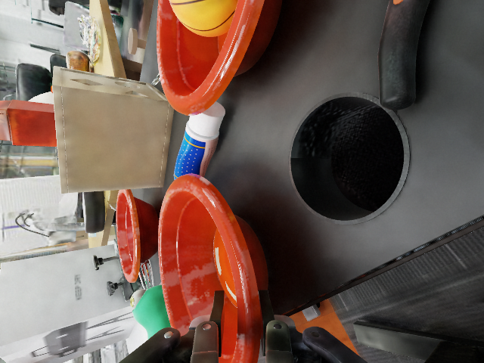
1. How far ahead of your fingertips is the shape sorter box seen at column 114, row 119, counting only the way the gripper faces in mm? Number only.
151
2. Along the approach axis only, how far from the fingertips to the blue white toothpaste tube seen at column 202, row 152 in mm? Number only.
77
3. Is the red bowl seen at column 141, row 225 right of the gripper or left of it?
left
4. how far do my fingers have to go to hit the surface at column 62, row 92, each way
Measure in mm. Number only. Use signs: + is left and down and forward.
(204, -184, 110)
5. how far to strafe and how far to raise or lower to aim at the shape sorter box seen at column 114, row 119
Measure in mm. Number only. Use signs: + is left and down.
(167, -163)
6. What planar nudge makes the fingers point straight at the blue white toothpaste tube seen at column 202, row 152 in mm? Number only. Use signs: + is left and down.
(41, -115)
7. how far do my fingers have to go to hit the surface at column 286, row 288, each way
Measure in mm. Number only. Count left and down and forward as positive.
(-34, -7, 9)
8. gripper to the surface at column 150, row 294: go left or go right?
left
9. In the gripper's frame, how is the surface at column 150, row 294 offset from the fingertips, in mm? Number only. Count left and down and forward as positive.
(130, 79, 161)
